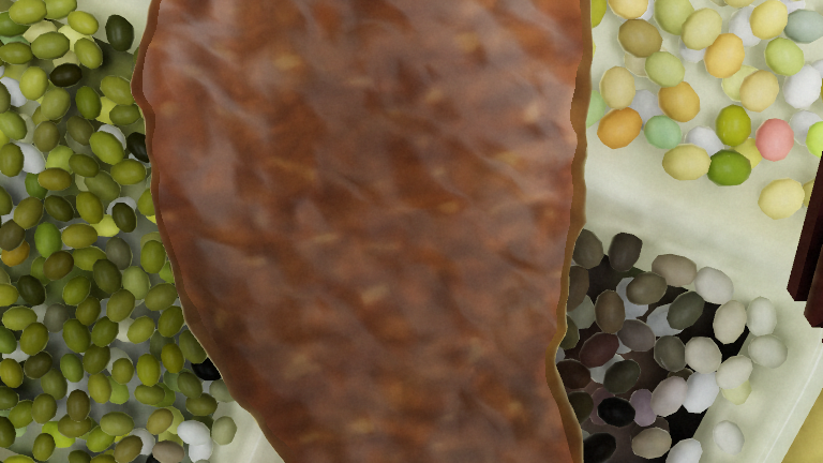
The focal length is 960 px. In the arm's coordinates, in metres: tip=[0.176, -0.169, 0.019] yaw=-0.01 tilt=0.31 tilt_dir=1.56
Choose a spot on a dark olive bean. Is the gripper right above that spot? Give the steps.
Dark olive bean: at (16, 237)
Where the gripper would land: (363, 121)
Offset right in the picture ≈ -0.053 m
Offset up in the picture ≈ -0.022 m
Picture right, in the arm's axes = (cos(yaw), sin(yaw)) = (cos(-0.01), sin(-0.01)) = (1.000, -0.010)
Picture up, in the arm's axes = (-sin(yaw), cos(yaw)) = (0.010, 1.000)
Move = offset right × picture right + offset up × picture up = -0.053 × (1.000, -0.010) + (-0.022) × (0.010, 1.000) = (-0.053, -0.021) m
Goal = tip + move = (0.176, -0.169) + (-0.053, -0.021) = (0.123, -0.190) m
Distance to move = √((-0.053)² + (-0.021)²) = 0.057 m
Lined up (within 0.02 m)? 0.057 ≥ 0.02, so no
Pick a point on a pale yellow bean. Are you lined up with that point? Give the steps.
Pale yellow bean: at (707, 24)
Where the gripper would land: (363, 121)
Offset right in the picture ≈ 0.052 m
Offset up in the picture ≈ 0.015 m
Picture right, in the arm's axes = (cos(yaw), sin(yaw)) = (cos(-0.01), sin(-0.01)) = (1.000, -0.010)
Picture up, in the arm's axes = (-sin(yaw), cos(yaw)) = (0.010, 1.000)
Move = offset right × picture right + offset up × picture up = 0.052 × (1.000, -0.010) + 0.015 × (0.010, 1.000) = (0.052, 0.014) m
Goal = tip + move = (0.176, -0.169) + (0.052, 0.014) = (0.228, -0.155) m
Distance to move = √(0.052² + 0.014²) = 0.054 m
Lined up (within 0.02 m)? 0.054 ≥ 0.02, so no
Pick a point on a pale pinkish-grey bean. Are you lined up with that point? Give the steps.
Pale pinkish-grey bean: at (666, 398)
Where the gripper would land: (363, 121)
Offset right in the picture ≈ 0.049 m
Offset up in the picture ≈ -0.045 m
Picture right, in the arm's axes = (cos(yaw), sin(yaw)) = (cos(-0.01), sin(-0.01)) = (1.000, -0.010)
Picture up, in the arm's axes = (-sin(yaw), cos(yaw)) = (0.010, 1.000)
Move = offset right × picture right + offset up × picture up = 0.049 × (1.000, -0.010) + (-0.045) × (0.010, 1.000) = (0.049, -0.045) m
Goal = tip + move = (0.176, -0.169) + (0.049, -0.045) = (0.225, -0.214) m
Distance to move = √(0.049² + (-0.045)²) = 0.067 m
Lined up (within 0.02 m)? 0.067 ≥ 0.02, so no
